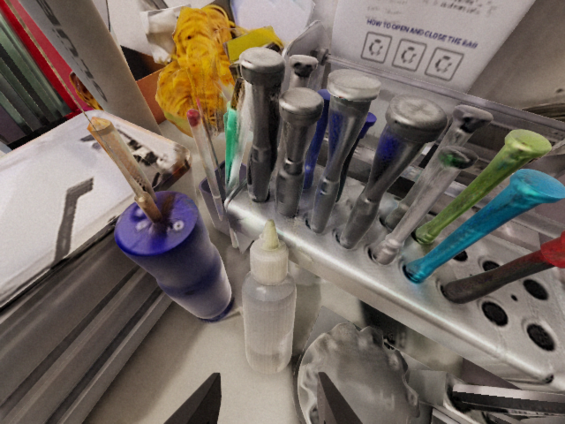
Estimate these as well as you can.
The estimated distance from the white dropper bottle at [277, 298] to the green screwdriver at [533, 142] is 0.131 m.
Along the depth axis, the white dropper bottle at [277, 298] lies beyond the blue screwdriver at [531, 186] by 0.064 m.
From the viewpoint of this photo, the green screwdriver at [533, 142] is 0.081 m away.
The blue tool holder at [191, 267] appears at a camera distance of 0.113 m.
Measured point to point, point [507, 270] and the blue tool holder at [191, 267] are 0.141 m apart.
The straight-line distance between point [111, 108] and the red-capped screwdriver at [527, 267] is 0.263 m.
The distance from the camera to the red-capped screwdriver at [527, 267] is 0.084 m.
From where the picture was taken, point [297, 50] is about 0.142 m away.
